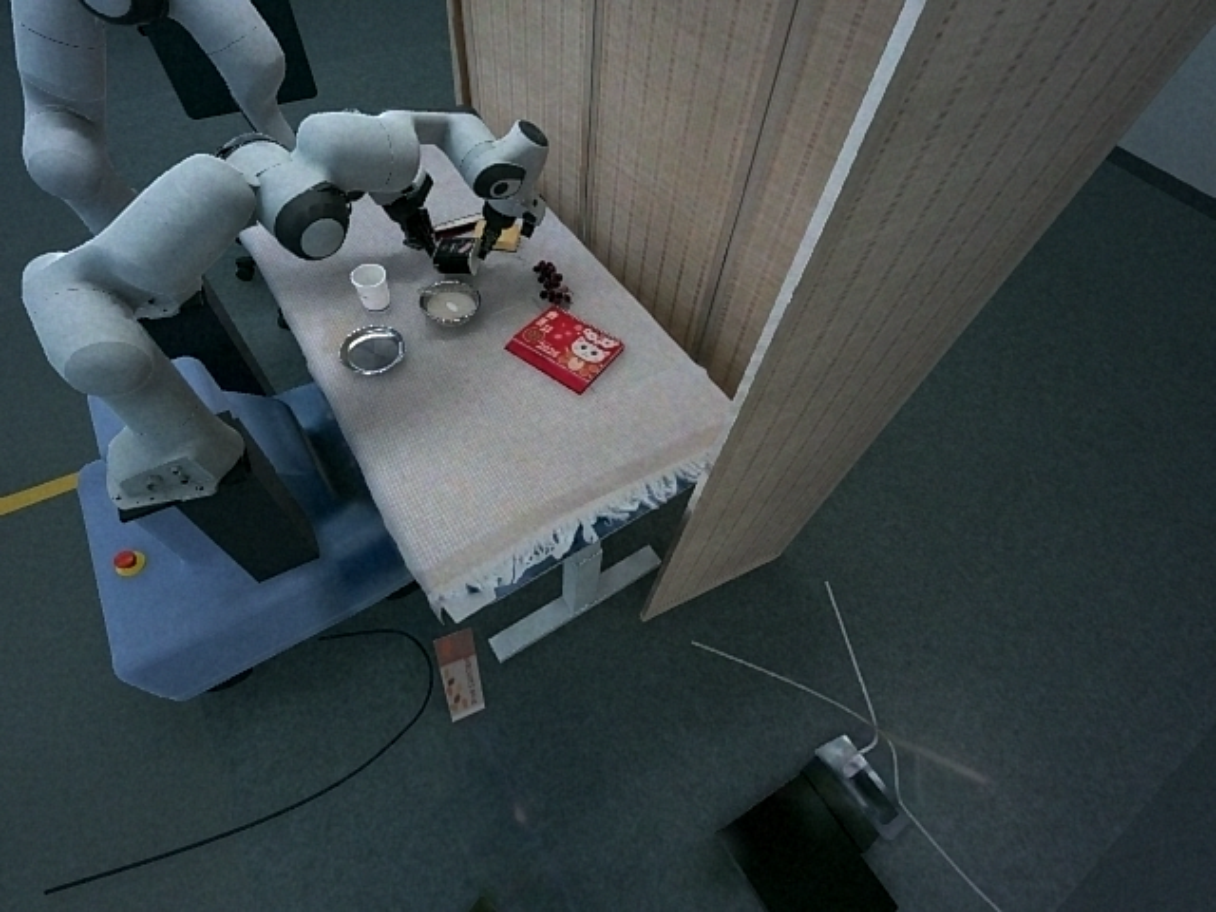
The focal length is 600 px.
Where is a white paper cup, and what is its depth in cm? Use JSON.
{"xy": [373, 282], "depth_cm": 135.3}
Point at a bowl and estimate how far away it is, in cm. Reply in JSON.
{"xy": [472, 299], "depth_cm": 136.6}
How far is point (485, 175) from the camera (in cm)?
112.0
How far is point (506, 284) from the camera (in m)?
1.44
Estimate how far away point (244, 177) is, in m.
0.84
